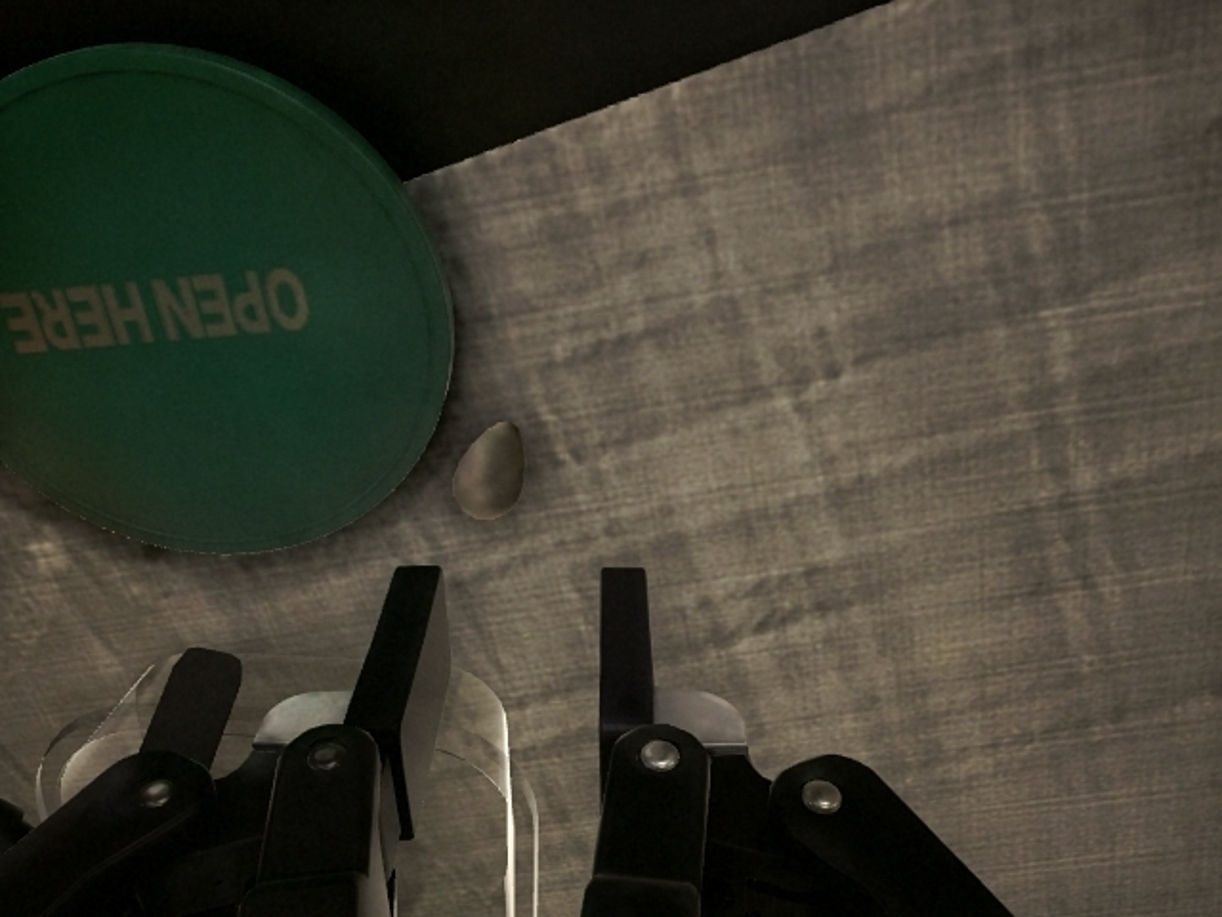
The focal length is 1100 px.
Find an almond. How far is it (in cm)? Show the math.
Position in the image: (489, 457)
Opposite edges: (456, 470), (525, 470)
Size in the image = 525 - 456 = 69 px
Actual size: about 1.2 cm
Distance = focal length * actual size / size in the image = 1100 * 1.2 / 69 = 19.1 cm
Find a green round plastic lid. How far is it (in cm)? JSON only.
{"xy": [222, 407], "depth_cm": 18.7}
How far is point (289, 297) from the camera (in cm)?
17.7
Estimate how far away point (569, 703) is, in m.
0.226
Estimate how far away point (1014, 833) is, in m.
0.244
